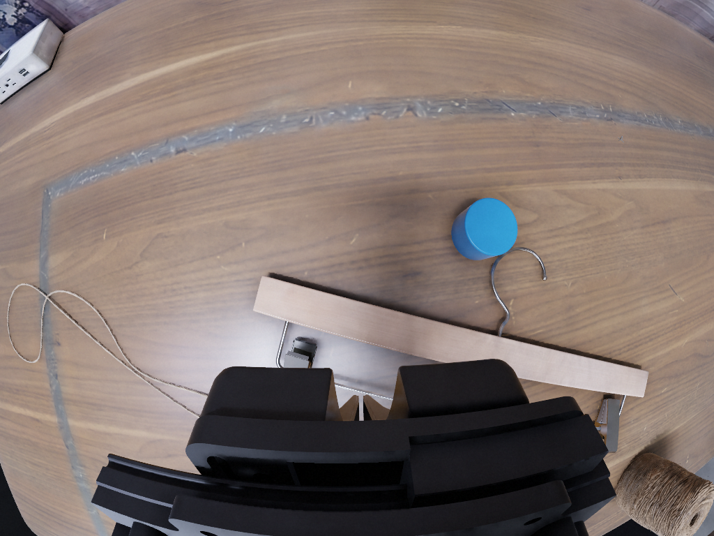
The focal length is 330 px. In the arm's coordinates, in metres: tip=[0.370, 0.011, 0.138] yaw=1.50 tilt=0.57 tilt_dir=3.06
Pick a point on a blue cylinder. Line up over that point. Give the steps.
Blue cylinder: pixel (484, 237)
Going straight down, the gripper lands at: (358, 367)
Error right in the image ≈ 0.086 m
Error up in the image ≈ 0.087 m
Image right, in the arm's axes = (cos(yaw), sin(yaw)) = (cos(1.50), sin(1.50)) = (0.071, 0.997)
Image up, in the arm's axes = (-sin(yaw), cos(yaw)) = (-0.997, 0.071)
Move = error right · image right + error up · image up = 0.086 · (0.071, 0.997) + 0.087 · (-0.997, 0.071) = (-0.081, 0.092) m
Goal = tip + move = (0.370, 0.011) + (-0.081, 0.092) = (0.289, 0.103) m
Length of the move = √((-0.081)² + 0.092²) = 0.123 m
Lined up before the move (within 0.02 m)? 0.123 ≥ 0.02, so no
